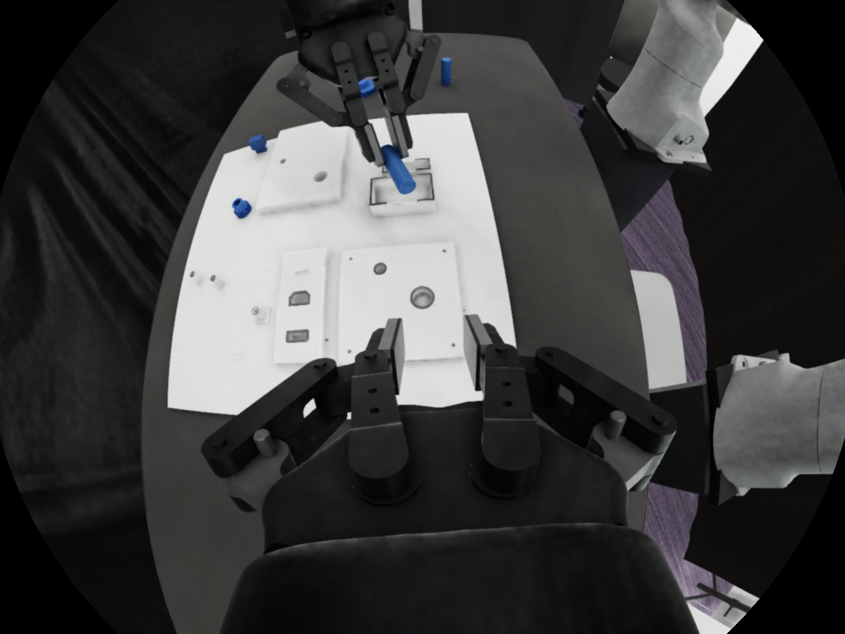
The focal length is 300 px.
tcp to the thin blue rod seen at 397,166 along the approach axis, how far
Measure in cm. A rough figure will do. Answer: Approx. 11 cm.
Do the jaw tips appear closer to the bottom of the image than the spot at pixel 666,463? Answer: No.
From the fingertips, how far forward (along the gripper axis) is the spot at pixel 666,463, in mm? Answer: Around 62 mm forward.
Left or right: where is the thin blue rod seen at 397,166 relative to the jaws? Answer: Left, as far as I can tell.
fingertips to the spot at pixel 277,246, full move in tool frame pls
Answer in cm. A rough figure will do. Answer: In the end effector's own frame, reaching the spot at pixel 277,246 takes a move of 17 cm to the left, 3 cm up and 17 cm forward.
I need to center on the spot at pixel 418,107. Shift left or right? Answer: Looks like left.
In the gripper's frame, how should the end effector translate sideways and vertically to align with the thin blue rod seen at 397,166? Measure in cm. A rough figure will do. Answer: It's 3 cm to the left and 10 cm up.
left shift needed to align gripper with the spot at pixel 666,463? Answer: No
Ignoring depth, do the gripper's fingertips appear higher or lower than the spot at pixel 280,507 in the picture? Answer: In the picture, the gripper's fingertips appear higher than the spot at pixel 280,507.
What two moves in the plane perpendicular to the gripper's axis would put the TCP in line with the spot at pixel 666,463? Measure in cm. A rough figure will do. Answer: The alignment correction needed for the spot at pixel 666,463 in the gripper's frame is 33 cm to the right and 23 cm down.
